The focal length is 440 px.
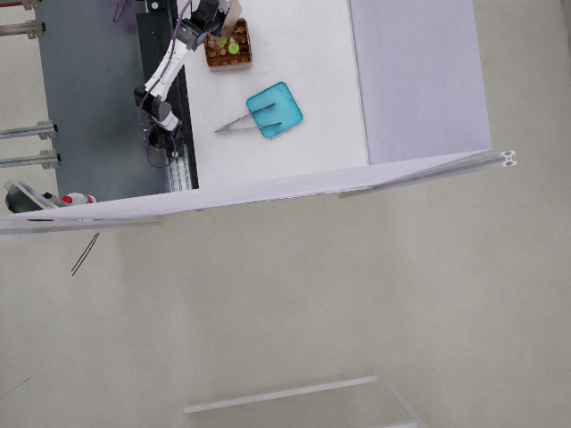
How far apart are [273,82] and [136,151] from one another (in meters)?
0.628

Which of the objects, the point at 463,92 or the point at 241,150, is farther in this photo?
the point at 241,150

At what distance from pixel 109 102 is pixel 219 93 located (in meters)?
0.448

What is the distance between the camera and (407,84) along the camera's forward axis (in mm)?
1343

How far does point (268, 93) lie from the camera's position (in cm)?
182.5

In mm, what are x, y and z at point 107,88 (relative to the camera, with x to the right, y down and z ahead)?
(-726, -512, 1780)

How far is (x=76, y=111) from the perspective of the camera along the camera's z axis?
176.9 centimetres

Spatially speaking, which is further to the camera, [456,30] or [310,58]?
[310,58]

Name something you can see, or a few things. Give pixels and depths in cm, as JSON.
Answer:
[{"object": "brown box", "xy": [224, 68], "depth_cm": 177.9}, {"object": "blue tray", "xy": [289, 110], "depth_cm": 183.0}]

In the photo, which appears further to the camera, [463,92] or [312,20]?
[312,20]

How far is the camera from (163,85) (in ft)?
4.312

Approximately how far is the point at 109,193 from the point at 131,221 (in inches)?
5.66

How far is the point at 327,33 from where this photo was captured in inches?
72.88

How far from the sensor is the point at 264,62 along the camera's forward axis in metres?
1.830

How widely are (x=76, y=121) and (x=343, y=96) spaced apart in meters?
1.098

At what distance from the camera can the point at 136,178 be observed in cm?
178.3

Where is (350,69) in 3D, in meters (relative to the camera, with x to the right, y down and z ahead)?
(0.269, -0.606, 1.856)

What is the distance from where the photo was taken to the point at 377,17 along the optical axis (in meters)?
1.529
